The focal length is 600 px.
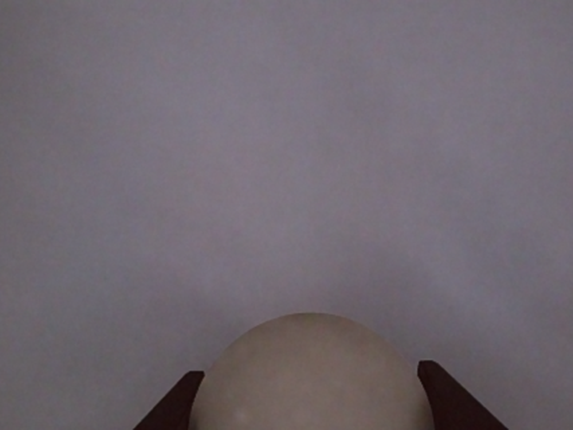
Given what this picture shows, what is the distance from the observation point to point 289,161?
0.562ft

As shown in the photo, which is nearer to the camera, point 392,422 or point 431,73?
point 392,422

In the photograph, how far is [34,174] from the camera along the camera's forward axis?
17.4cm

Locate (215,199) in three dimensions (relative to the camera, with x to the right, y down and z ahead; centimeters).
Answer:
(-2.0, -0.4, 17.0)

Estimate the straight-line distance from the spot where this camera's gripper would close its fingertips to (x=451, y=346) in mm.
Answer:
64

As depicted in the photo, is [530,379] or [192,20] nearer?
[530,379]

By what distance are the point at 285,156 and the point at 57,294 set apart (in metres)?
0.074

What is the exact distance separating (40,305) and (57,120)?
0.173 feet

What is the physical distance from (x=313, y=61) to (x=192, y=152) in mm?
44

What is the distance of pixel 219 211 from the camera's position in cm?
17.0

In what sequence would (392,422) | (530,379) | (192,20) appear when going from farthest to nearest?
(192,20), (530,379), (392,422)

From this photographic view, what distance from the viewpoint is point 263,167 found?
171 millimetres

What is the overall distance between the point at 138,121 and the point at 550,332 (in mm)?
129

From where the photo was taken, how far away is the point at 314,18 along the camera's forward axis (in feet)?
0.586

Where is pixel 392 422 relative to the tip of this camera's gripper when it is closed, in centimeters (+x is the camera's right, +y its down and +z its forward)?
(1.0, -0.4, -2.8)

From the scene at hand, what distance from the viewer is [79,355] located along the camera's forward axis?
0.540ft

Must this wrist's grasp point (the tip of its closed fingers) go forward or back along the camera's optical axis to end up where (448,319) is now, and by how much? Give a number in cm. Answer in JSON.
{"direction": "forward", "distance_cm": 5.1}

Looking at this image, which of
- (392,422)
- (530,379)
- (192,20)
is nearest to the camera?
(392,422)

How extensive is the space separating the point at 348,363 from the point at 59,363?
0.106 metres

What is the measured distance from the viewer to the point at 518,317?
16.2 cm

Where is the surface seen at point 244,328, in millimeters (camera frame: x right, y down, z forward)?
(-11, 31, 164)

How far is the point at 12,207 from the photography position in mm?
172

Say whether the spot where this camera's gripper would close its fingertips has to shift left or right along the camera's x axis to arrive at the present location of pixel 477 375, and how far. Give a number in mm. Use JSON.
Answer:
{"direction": "right", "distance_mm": 46}

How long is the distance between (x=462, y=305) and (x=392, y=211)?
0.032 metres

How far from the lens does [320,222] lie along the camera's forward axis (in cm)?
16.8

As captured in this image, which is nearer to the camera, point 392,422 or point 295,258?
point 392,422

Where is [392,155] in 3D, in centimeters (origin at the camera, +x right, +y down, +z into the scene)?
(3.0, -1.7, 17.1)
